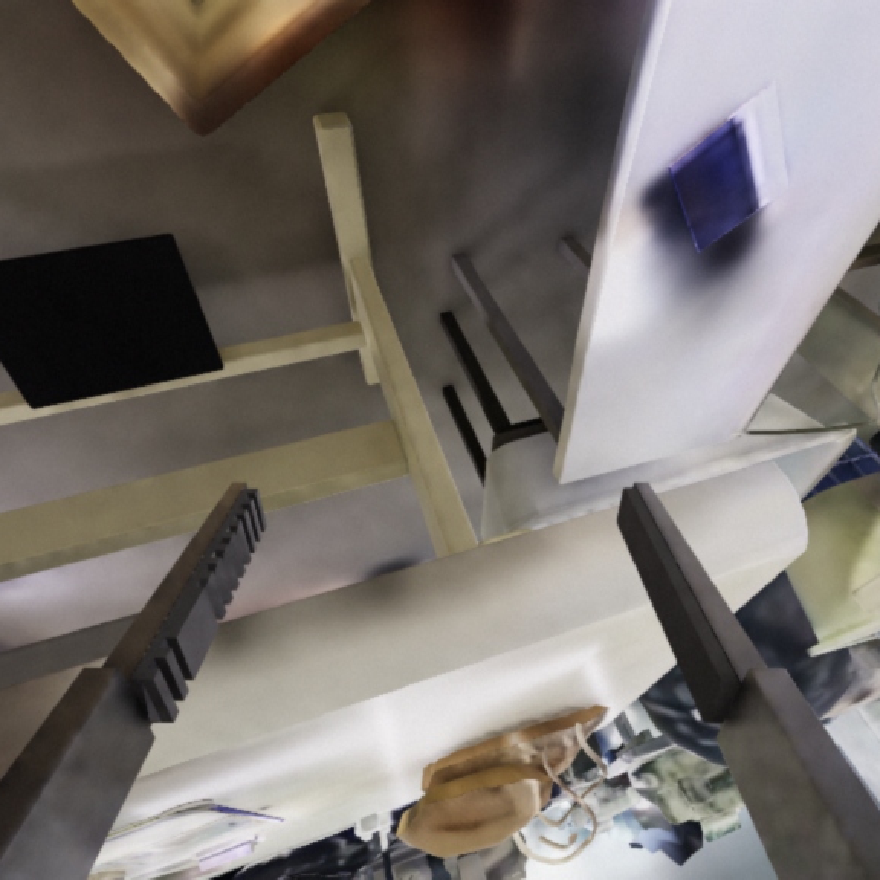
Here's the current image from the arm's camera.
Getting the fingertips onto the dark blue block @ x=715, y=162 requires moving 8.0 inches to the right, 2.6 inches up and 13.1 inches forward.
Seen from the camera, the surface at x=162, y=857 lies at a depth of 14.6 inches.
To touch the surface at x=760, y=113, the robot must shift its gripper 8.8 inches to the right, 3.8 inches up and 12.9 inches forward.
